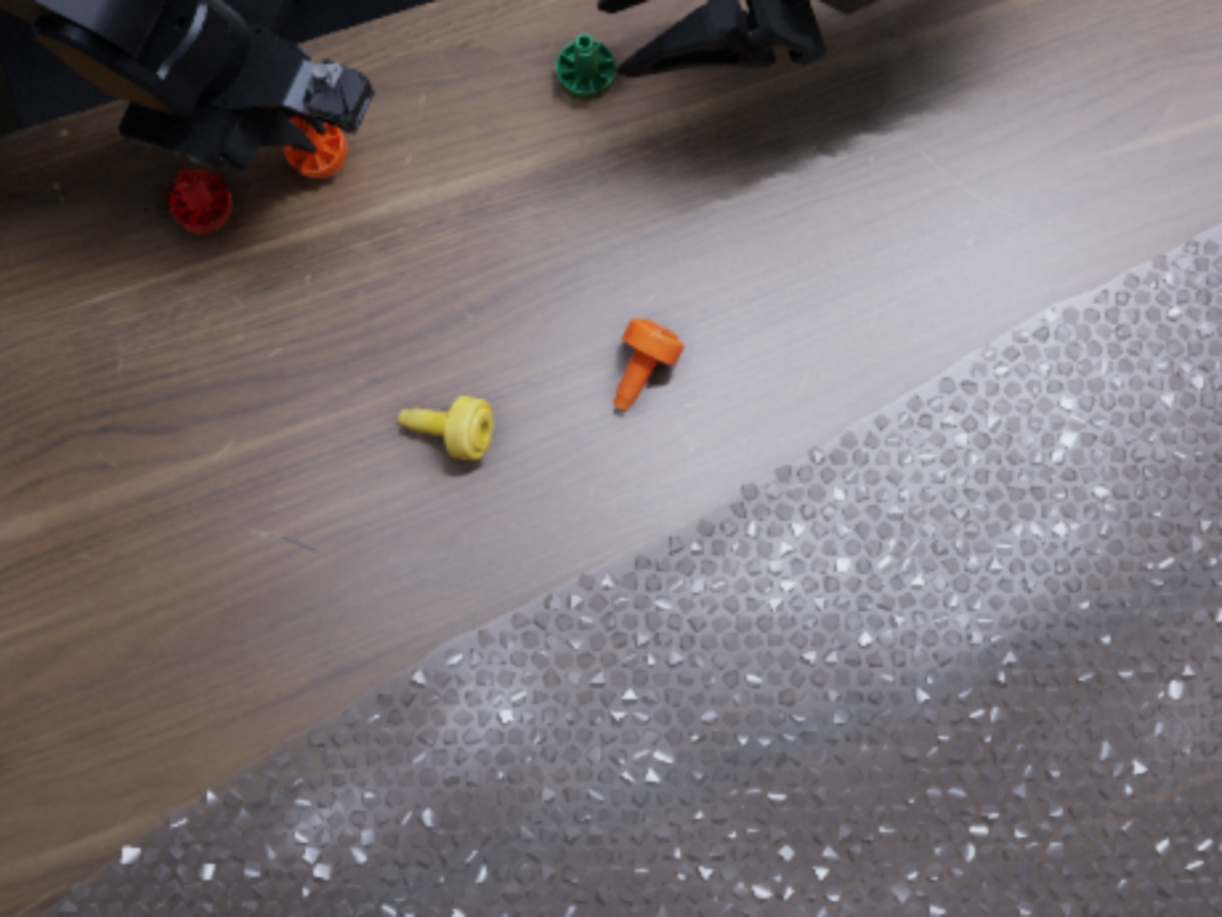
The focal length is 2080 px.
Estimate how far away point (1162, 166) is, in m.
1.21
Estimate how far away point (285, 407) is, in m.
1.15
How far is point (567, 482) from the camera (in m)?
1.14
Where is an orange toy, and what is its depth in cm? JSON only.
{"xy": [649, 352], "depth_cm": 113.1}
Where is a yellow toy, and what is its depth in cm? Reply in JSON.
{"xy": [463, 421], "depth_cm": 111.3}
